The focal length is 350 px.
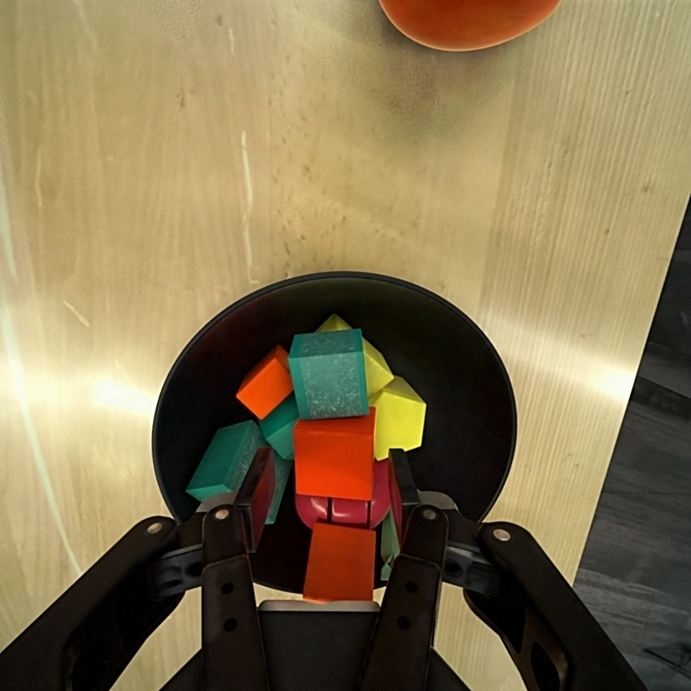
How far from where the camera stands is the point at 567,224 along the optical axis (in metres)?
0.210

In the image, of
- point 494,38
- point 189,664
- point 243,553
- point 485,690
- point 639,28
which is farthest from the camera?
point 485,690

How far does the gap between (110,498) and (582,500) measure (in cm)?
34.3

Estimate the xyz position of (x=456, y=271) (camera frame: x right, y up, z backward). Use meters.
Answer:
(0.067, 0.045, -0.212)

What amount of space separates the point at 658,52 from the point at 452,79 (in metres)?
0.115

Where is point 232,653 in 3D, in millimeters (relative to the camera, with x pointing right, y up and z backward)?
(-23, -62, -70)

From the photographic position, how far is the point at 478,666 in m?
0.315

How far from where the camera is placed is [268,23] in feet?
0.555

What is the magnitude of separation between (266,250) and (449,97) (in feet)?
0.418

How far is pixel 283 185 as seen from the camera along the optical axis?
190 mm

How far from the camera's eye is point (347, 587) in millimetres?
163

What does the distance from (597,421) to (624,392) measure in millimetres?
27

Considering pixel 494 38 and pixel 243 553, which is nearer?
pixel 243 553

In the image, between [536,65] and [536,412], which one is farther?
[536,412]

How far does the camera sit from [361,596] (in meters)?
0.162

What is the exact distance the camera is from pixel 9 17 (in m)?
0.159

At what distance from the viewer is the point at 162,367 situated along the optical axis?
211mm
